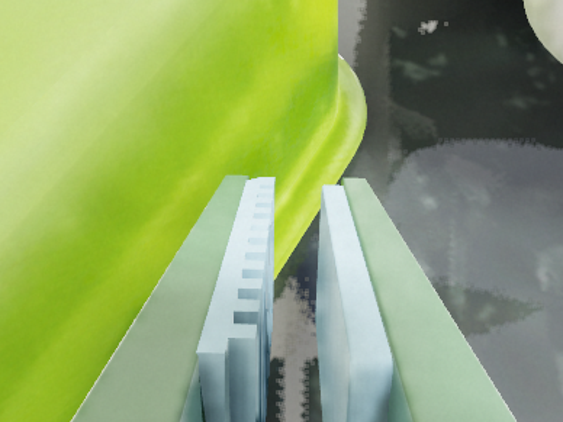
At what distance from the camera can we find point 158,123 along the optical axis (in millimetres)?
73

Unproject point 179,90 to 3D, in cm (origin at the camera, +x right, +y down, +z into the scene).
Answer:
(-1.4, -1.6, 7.4)

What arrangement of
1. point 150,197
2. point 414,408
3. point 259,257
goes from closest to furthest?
point 414,408, point 259,257, point 150,197

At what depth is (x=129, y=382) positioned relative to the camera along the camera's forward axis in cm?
3.4

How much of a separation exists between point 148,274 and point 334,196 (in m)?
0.033

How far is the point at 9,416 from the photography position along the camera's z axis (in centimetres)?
6.9

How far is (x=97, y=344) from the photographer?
0.081 metres

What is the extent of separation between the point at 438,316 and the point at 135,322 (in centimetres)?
2.4

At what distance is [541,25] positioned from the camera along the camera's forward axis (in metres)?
0.086

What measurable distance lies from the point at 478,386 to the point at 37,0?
65 millimetres

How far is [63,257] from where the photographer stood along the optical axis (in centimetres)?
6.6

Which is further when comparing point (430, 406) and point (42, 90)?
point (42, 90)

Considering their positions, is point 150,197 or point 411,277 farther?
point 150,197

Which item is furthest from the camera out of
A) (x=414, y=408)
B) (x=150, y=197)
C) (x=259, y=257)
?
(x=150, y=197)

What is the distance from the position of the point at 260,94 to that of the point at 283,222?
38mm

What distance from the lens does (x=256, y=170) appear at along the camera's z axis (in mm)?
107

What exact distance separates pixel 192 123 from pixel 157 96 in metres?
0.010

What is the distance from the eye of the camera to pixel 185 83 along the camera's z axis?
0.075 metres

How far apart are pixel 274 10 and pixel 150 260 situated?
44 mm

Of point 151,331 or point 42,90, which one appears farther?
point 42,90

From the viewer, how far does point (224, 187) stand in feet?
0.247

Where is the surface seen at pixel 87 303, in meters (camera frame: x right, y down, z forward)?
(-0.026, 0.013, 0.075)

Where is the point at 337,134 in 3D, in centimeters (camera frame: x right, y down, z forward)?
(1.4, -1.9, 13.9)
